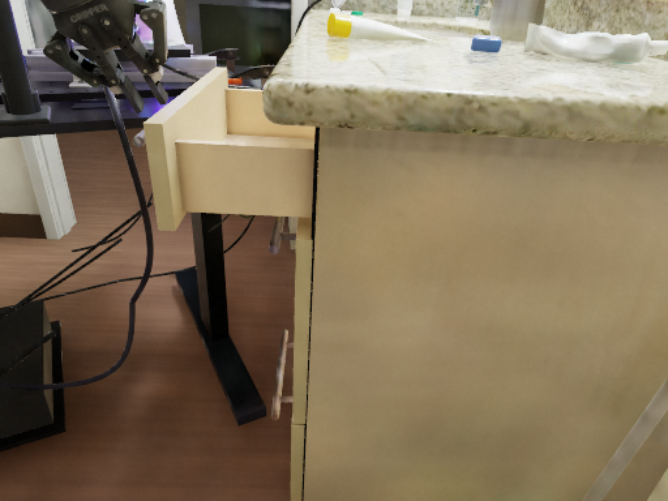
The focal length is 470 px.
**Question:** The crumpled white toothpaste tube seen at (606, 45) is how far from the camera? I need it in cm.
**Answer:** Close to 59.6 cm.

**Question:** I'm wondering how far the bathroom furniture seen at (296, 445) is from the blue case seen at (485, 42). I need it in cm.
**Answer:** Approximately 60.9 cm.

**Question:** The bathroom furniture seen at (296, 445): more than 84 cm from the lens or not?
**Answer:** no

**Question:** From the viewpoint of this shot, is the blue case seen at (485, 42) under 100 cm away?
**Answer:** yes

**Question:** i need the depth for the spot at (240, 410)
I need it in cm.
**Answer:** 105.4 cm, roughly.

**Question:** From where this photo was taken, how far away is the spot at (3, 251)? I need it in cm.
**Answer:** Close to 168.9 cm.

**Question:** How far off is the spot at (419, 59) from whoever took this picture? I need it in cm.
**Answer:** 54.7 cm.

